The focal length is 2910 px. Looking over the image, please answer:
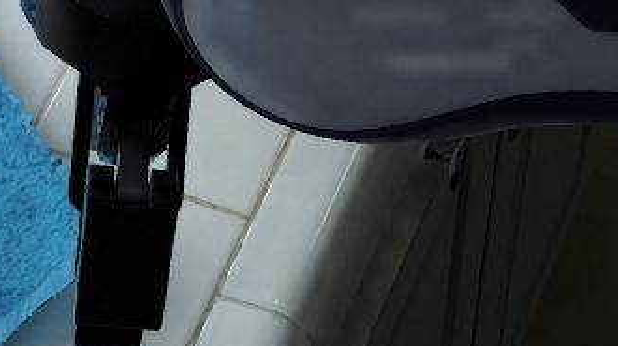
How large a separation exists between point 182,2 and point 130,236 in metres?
0.19

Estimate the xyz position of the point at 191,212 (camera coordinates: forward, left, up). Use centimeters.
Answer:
(123.2, 5.0, -1.7)

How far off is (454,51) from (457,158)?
29.09 inches

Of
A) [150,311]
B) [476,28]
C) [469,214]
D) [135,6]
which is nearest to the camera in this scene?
[476,28]

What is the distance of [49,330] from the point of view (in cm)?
119.9

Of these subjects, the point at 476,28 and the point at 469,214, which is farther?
the point at 469,214

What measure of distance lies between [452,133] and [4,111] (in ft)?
1.92

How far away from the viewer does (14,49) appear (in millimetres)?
1277

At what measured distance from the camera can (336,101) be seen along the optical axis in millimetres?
671

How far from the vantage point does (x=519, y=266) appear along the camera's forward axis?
1.97 m

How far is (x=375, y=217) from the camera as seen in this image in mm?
1264

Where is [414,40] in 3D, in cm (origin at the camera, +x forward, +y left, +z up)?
(65.2, -2.4, 3.0)

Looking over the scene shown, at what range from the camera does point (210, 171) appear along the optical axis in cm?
124.4

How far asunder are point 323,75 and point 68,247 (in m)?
0.54

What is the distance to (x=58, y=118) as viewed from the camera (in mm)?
1257

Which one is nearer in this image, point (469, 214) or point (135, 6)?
point (135, 6)

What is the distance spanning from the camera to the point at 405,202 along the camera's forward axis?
139.7 cm

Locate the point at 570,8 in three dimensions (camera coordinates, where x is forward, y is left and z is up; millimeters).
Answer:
(637, -57, 36)

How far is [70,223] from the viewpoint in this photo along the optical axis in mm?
1203

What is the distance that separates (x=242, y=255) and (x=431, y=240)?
1.050 feet

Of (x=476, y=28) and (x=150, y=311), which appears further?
(x=150, y=311)

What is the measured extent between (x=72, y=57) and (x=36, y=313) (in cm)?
36.9

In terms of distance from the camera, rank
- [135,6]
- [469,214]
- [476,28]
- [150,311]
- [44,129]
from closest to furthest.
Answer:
1. [476,28]
2. [135,6]
3. [150,311]
4. [44,129]
5. [469,214]
